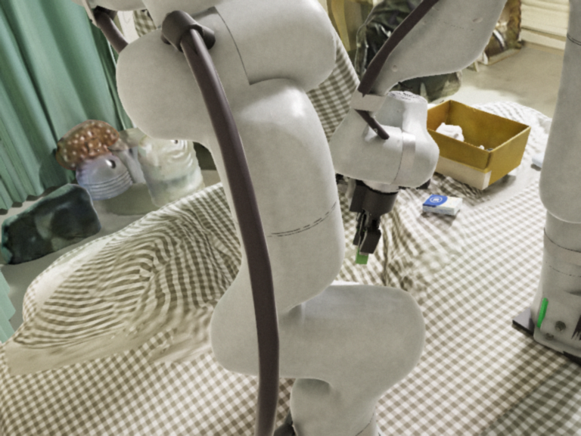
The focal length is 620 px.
Tell me the distance from the viewpoint to point (426, 131). In m, please. Digits only.
Answer: 1.03
Tell me the distance from the viewpoint to point (41, 206). In m, please. Digits only.
Answer: 2.77
Tell me the distance from the viewpoint to point (178, 291). In m, please. Digits only.
Answer: 1.25
Tell me the distance from the viewpoint to point (330, 223). In m, please. Digits only.
Answer: 0.61
